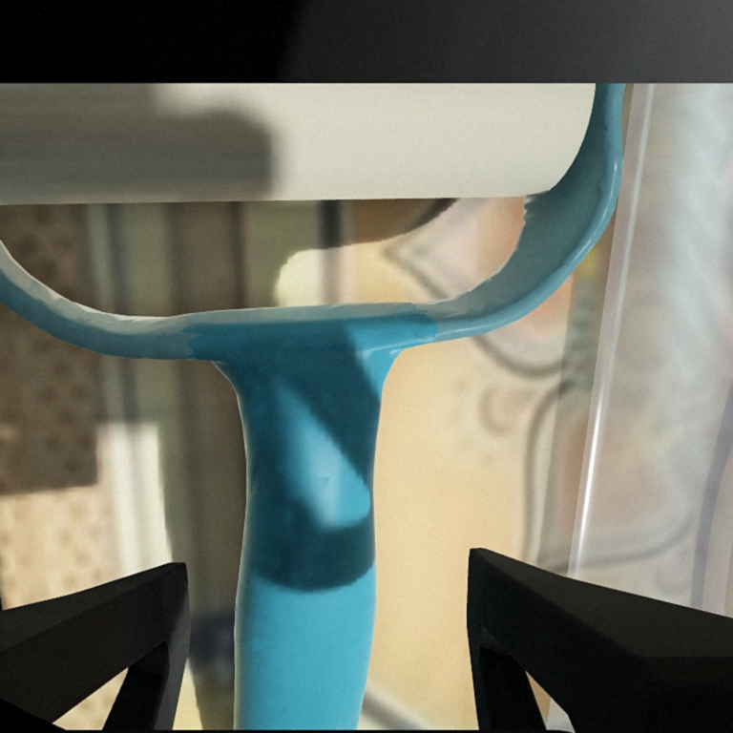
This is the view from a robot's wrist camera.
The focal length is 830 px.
Right or left: which way to slide the gripper toward the spot at pixel column 242, row 621?
left
To aim at the spot at pixel column 519, row 174, where should the TCP go, across and up or down, in millimetres? Just the number. Positive means right and up.
[+32, +67]
In the eye-in-hand camera, how far vertically is the spot at pixel column 479, row 107 from the gripper's approach line, in millimetres? Just the number. Use signs: + is up.
+77
wrist camera: gripper needs up or down to point at the spot at pixel column 242, row 621?
down
How much left-right adjustment before the fingers are lined up with the spot at pixel column 479, row 107, in millimetres? Just the number. Positive means right.
+24
Tell me how much farther the gripper must advance to line up with the spot at pixel column 242, row 621. Measure in millimetres. Just the number.
7
Give me the depth of the spot at pixel column 479, row 107. Measure in millimetres. Just the number.
129
In the approach direction, what's the distance between the fingertips and the spot at pixel column 519, row 174, in millimetres? Just the number.
21
